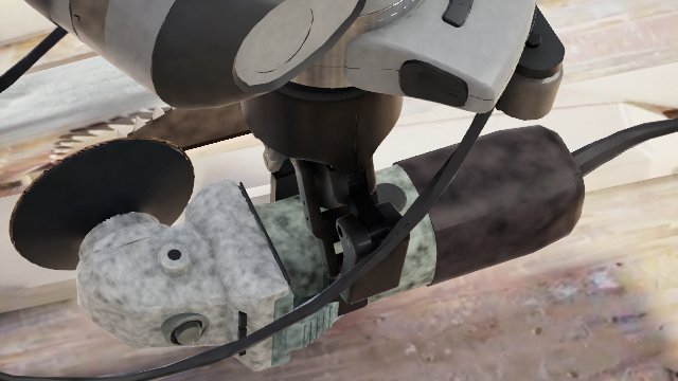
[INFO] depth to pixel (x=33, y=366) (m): 1.32
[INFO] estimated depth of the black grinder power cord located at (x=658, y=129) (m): 1.30
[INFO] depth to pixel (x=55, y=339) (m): 1.33
